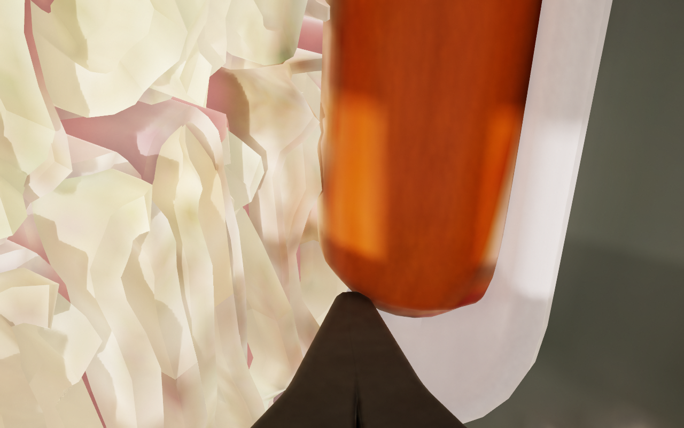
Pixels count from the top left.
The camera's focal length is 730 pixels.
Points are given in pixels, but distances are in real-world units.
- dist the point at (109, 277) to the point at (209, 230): 2.1 cm.
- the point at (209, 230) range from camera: 9.0 cm.
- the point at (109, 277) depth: 7.1 cm.
